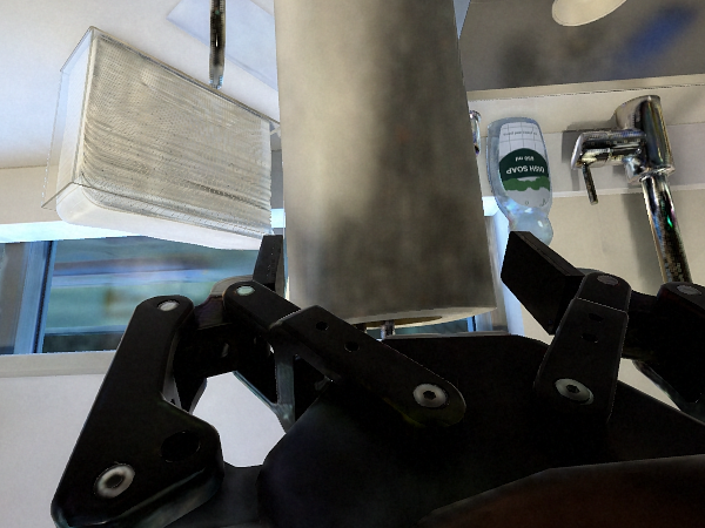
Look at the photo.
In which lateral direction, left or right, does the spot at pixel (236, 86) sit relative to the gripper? The answer is left.
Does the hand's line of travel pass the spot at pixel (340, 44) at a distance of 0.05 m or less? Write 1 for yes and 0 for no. 0
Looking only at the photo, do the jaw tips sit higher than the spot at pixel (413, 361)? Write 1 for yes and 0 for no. 1.
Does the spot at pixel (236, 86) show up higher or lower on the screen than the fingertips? In the photo, the spot at pixel (236, 86) appears higher than the fingertips.
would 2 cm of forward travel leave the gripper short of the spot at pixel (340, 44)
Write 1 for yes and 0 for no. 1
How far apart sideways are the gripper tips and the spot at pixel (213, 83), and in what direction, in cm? 7.4 cm left to line up with the spot at pixel (213, 83).
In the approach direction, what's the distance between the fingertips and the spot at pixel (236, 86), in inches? 16.3 in forward.
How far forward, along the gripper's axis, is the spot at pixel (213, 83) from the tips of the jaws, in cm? Approximately 5.5 cm.
